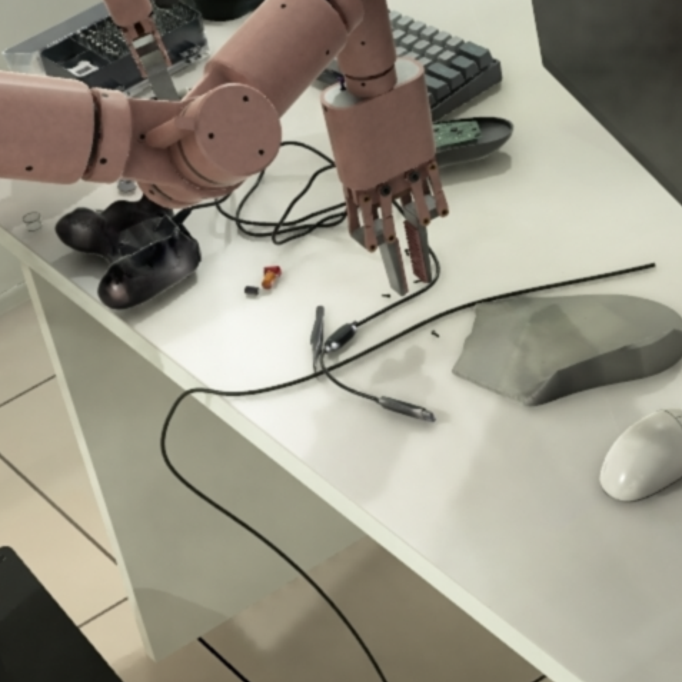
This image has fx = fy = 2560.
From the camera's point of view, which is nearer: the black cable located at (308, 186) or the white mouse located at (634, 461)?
Of the black cable located at (308, 186) and the white mouse located at (634, 461), the lower depth value goes to the white mouse.
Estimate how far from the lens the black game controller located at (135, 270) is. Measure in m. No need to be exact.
Measured from the camera, the black game controller located at (135, 270) is 2.3 meters away.
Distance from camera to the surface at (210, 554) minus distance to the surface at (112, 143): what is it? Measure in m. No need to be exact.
The surface at (210, 554) is more remote from the camera than the surface at (112, 143) by 1.3 meters.
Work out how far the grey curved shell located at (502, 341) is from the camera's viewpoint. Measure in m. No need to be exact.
The z-distance from the camera to the grey curved shell located at (502, 341) is 2.2 meters.
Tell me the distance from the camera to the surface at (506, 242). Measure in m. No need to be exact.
The camera's distance to the surface at (506, 242) comes out to 2.3 meters.
